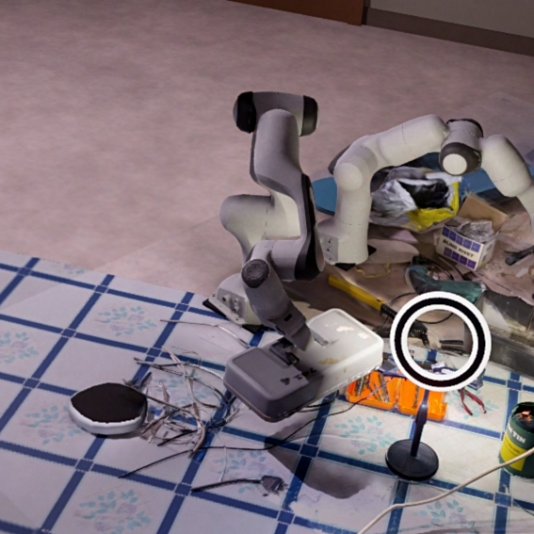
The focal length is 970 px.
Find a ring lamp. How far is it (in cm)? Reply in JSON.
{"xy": [413, 459], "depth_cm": 241.0}
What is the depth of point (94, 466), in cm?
231.8
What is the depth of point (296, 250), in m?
2.28
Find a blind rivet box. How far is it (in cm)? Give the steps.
Position in the image: (473, 260)
Edges: (448, 221), (494, 244)
Apparent size = √((494 − 448)² + (244 − 221)²) = 51 px
Physical size ≈ 16.8 cm
Depth = focal length × physical size ÷ apparent size = 970 × 16.8 ÷ 51 = 319.5 cm
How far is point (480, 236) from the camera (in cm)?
312.9
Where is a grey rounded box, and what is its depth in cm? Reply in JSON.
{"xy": [274, 366], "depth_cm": 235.5}
